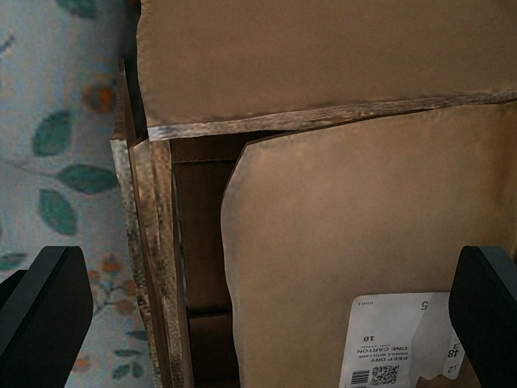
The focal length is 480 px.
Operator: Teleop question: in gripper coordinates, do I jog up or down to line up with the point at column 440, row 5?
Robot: up
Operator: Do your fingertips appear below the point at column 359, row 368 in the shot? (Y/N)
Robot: N
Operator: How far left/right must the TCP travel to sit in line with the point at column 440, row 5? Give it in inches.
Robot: 3.4 inches right
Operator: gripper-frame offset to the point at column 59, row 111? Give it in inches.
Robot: 5.7 inches left, then 1.7 inches down, then 9.2 inches forward
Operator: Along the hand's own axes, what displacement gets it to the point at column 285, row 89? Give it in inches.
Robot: 0.3 inches right, then 0.5 inches up, then 3.9 inches forward
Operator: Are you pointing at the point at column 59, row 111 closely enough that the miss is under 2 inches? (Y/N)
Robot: N
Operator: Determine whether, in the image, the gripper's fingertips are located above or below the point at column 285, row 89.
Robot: below
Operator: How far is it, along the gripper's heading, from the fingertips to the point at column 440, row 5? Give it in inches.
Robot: 6.1 inches
